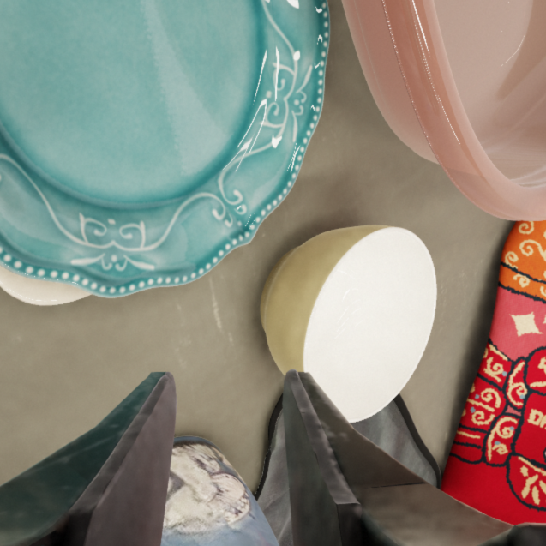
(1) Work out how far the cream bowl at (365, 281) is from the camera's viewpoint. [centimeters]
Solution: 42.4 centimeters.
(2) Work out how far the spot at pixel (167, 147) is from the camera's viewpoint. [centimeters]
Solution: 28.7 centimeters.
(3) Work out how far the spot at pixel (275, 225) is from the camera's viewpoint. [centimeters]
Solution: 38.4 centimeters.
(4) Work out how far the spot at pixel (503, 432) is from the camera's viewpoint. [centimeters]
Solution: 55.3 centimeters.
